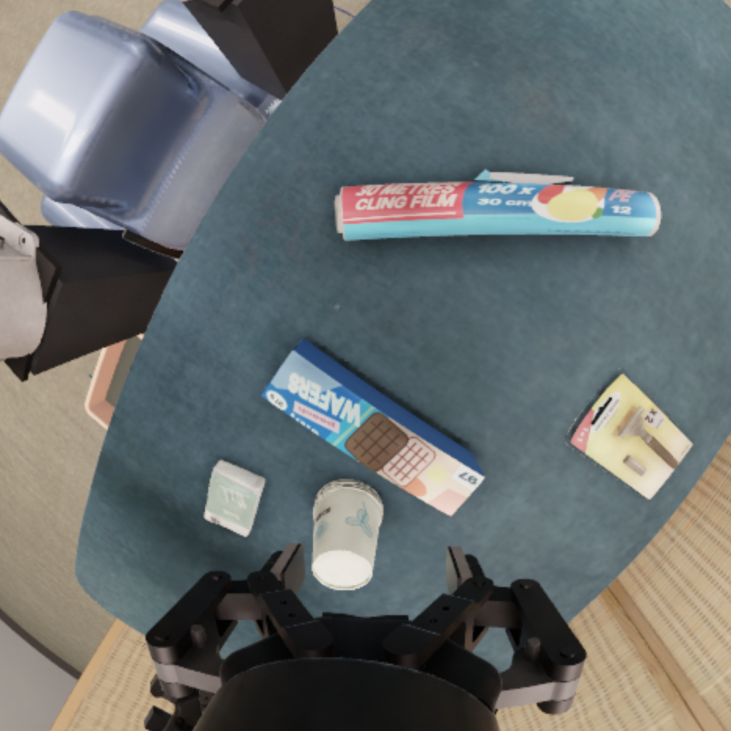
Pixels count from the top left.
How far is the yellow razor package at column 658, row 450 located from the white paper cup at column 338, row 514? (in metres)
About 0.37 m apart.
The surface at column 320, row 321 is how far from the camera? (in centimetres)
Around 36 cm.
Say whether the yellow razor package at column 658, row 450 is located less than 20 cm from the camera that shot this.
No
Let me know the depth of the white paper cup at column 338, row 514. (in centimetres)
It's 35 cm away.
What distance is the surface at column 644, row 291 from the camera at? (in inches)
The camera is 13 in from the surface at column 644, row 291.
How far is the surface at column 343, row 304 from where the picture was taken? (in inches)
It's 14 in away.
